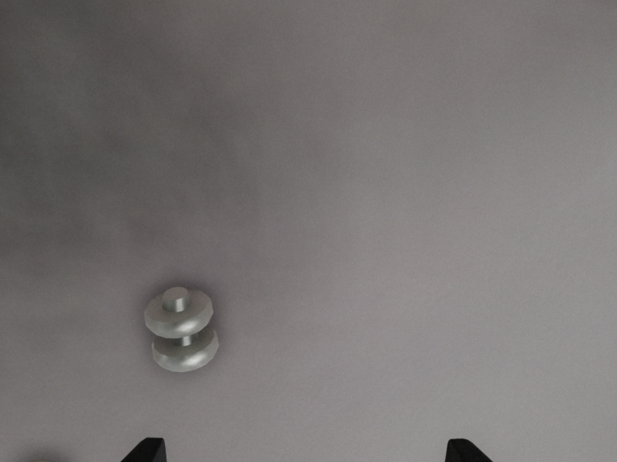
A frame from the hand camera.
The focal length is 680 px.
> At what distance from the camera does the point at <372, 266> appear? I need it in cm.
Around 13.8 centimeters
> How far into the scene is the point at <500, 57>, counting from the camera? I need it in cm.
Around 12.0 centimeters
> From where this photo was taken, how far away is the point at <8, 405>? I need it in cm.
Around 15.0 centimeters
